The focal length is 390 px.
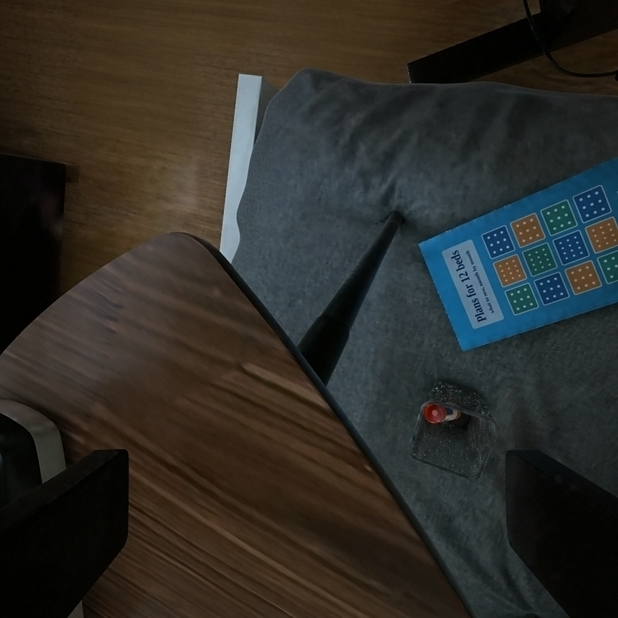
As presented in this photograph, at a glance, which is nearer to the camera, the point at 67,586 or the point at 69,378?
the point at 67,586

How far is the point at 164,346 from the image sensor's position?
146mm

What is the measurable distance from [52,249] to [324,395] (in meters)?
1.468

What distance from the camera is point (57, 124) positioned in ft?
4.280

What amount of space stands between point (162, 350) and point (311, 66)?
1.116 metres

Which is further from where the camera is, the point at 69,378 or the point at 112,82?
the point at 112,82

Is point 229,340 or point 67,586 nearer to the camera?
point 67,586

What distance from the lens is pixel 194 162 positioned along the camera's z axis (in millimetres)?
1196

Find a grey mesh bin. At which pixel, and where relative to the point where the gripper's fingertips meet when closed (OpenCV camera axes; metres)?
[463,422], offset (0.245, 0.139, 0.526)

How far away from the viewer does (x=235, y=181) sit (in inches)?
29.50

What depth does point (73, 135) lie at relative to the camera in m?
1.296

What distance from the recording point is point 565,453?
2.009 ft

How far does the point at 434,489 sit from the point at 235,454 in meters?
0.619

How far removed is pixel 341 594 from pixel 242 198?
626mm

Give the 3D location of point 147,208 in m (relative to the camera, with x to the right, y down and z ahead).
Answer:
(-0.522, -0.325, 1.275)

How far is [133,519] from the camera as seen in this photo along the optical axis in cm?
17.6

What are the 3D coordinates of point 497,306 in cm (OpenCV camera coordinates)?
(24.5, -0.3, 51.3)

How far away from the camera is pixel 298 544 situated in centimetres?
14.8
